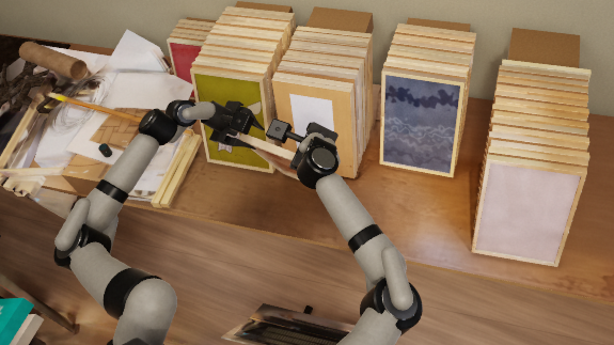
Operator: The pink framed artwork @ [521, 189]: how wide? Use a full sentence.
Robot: Measured across, the pink framed artwork @ [521, 189] comes to 0.21 m.
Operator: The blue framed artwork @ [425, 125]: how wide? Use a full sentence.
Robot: Measured across, the blue framed artwork @ [425, 125] comes to 0.21 m.
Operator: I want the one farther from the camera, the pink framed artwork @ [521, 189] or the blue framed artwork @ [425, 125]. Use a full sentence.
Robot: Ranking the pink framed artwork @ [521, 189] and the blue framed artwork @ [425, 125] by depth, the farther comes out as the blue framed artwork.
